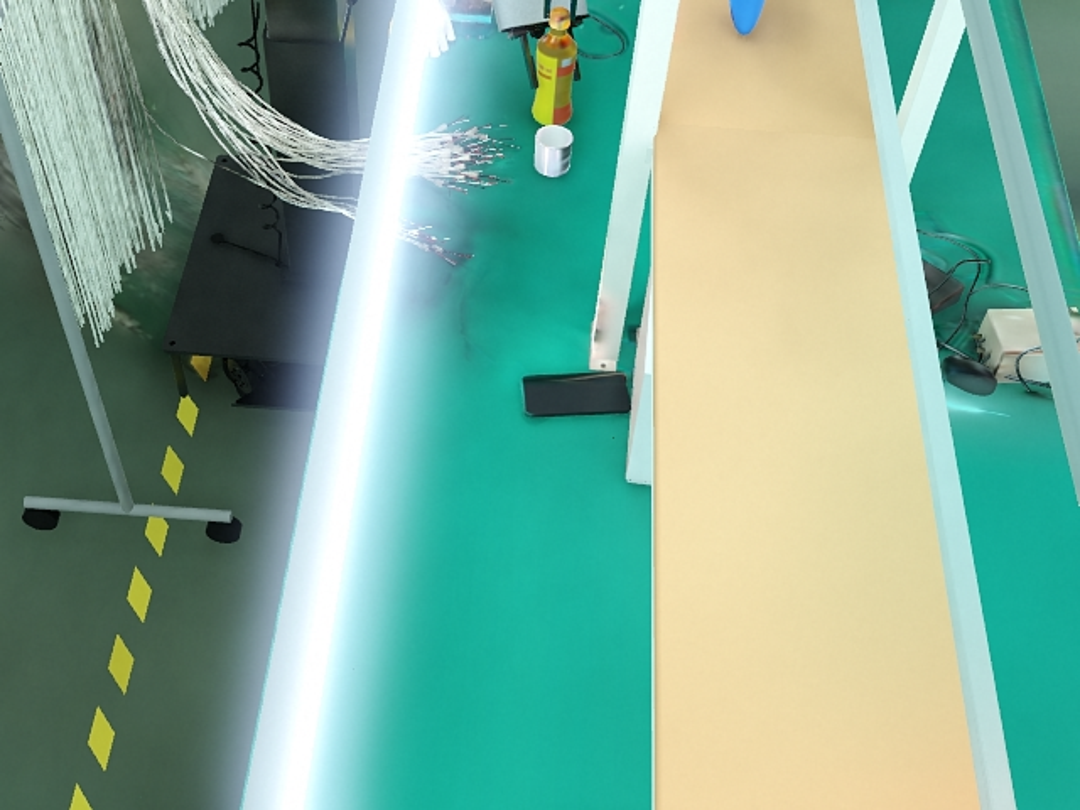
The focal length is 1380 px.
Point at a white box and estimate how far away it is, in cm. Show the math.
Position in the image: (1004, 340)
Endpoints: (1007, 309), (1007, 383)
Apparent size = 383 − 309 = 74 px
True size ≈ 11.4 cm
Depth = focal length × true size / apparent size = 1380 × 11.4 / 74 = 212.6 cm
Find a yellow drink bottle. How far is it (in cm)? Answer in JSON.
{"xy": [550, 59], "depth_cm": 232.9}
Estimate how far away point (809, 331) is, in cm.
156.8
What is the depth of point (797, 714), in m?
1.271
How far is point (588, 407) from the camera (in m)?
2.047
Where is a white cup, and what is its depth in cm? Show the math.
Position in the image: (554, 149)
Endpoints: (554, 124), (554, 177)
Apparent size = 177 − 124 = 53 px
True size ≈ 8.9 cm
Depth = focal length × true size / apparent size = 1380 × 8.9 / 53 = 231.7 cm
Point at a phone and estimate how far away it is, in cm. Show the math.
Position in the image: (606, 392)
Endpoints: (521, 396), (629, 392)
Apparent size = √((629 − 521)² + (396 − 392)²) = 108 px
True size ≈ 16.1 cm
Depth = focal length × true size / apparent size = 1380 × 16.1 / 108 = 205.7 cm
